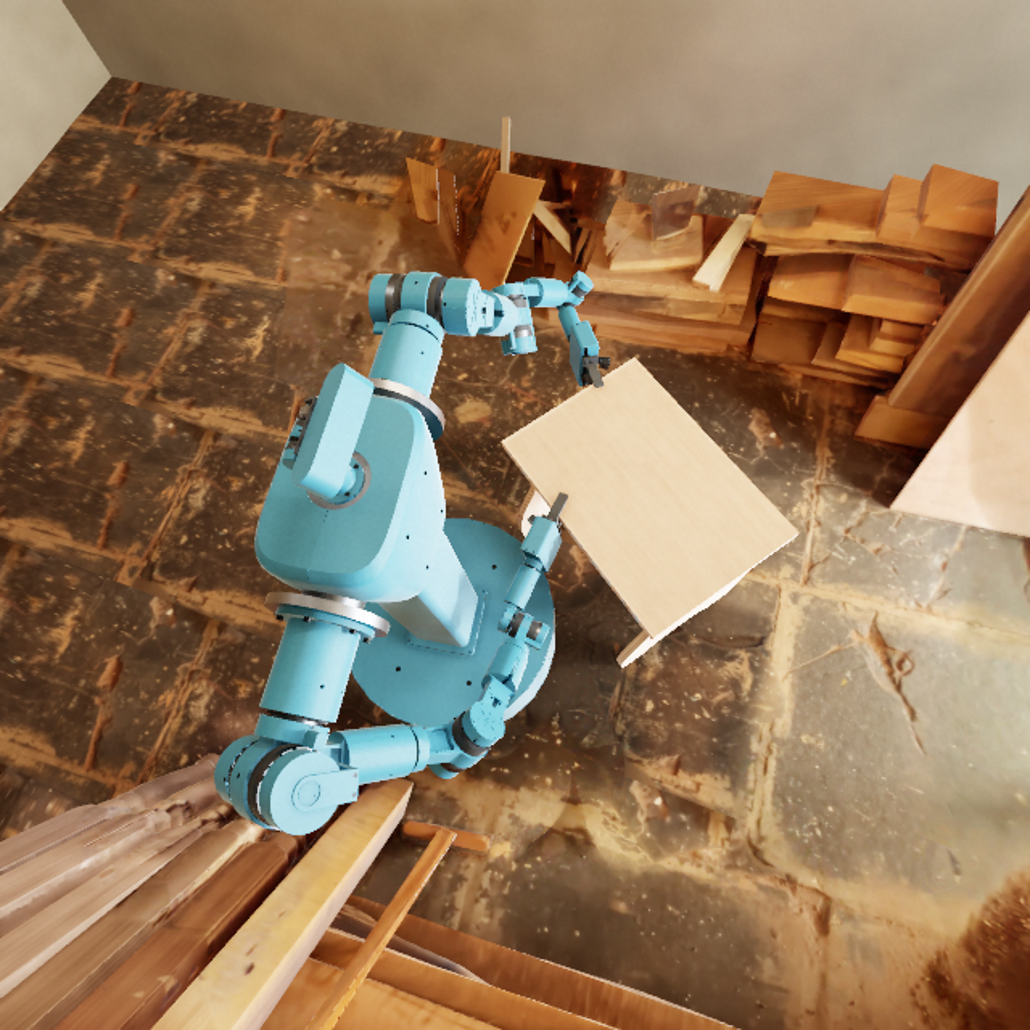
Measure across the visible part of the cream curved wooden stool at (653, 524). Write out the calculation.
True size ≈ 57.8 cm
Opposite edges: (563, 402), (712, 603)
Size in pixels = √((712 - 563)² + (603 - 402)²) = 250 px
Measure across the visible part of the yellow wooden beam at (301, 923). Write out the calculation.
True size ≈ 13.4 cm
Opposite edges: (270, 895), (320, 939)
Size in pixels = √((320 - 270)² + (939 - 895)²) = 67 px
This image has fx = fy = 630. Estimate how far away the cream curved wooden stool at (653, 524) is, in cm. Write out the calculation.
Depth = focal length × true size / size in pixels = 630 × 57.8 / 250 = 145.7 cm
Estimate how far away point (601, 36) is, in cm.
211.3
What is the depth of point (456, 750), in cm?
107.7
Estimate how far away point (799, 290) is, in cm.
184.1
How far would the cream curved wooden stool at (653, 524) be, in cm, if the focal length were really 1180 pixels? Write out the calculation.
Depth = focal length × true size / size in pixels = 1180 × 57.8 / 250 = 272.8 cm
